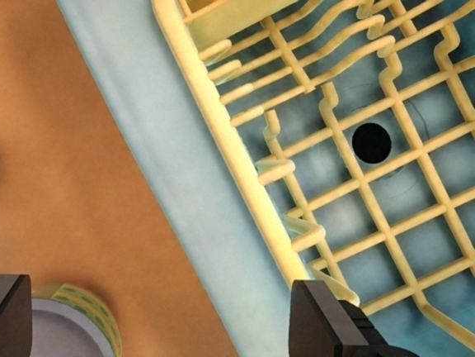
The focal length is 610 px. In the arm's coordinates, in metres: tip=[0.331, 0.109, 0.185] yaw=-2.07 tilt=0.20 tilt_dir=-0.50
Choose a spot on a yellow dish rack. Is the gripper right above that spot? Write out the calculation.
Yellow dish rack: at (181, 22)
Where the gripper would land: (161, 248)
Offset right in the image ≈ 0.005 m
Offset up in the image ≈ 0.085 m
Image right, in the arm's axes = (cos(yaw), sin(yaw)) = (cos(-2.07), sin(-2.07)) = (-0.479, -0.878)
Image up, in the arm's axes = (-sin(yaw), cos(yaw)) = (0.878, -0.479)
Move = offset right × image right + offset up × image up = 0.005 × (-0.479, -0.878) + 0.085 × (0.878, -0.479) = (0.072, -0.045) m
New position = tip + move = (0.331, 0.109) + (0.072, -0.045) = (0.403, 0.064) m
Distance to move = √(0.072² + (-0.045)²) = 0.085 m
Lined up (within 0.02 m)? 0.085 ≥ 0.02, so no
